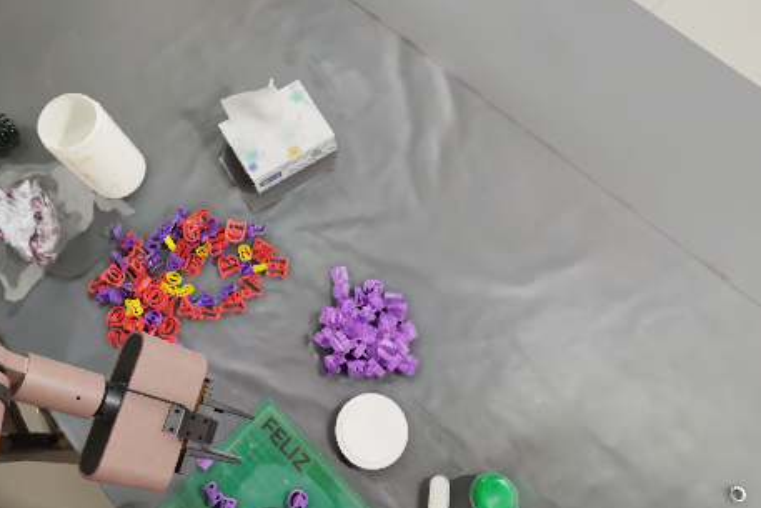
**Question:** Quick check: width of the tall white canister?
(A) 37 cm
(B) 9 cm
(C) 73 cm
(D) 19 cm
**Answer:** (B)

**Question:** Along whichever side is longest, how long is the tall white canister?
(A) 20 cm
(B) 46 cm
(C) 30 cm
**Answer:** (A)

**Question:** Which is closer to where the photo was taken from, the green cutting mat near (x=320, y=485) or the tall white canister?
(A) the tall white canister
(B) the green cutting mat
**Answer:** (B)

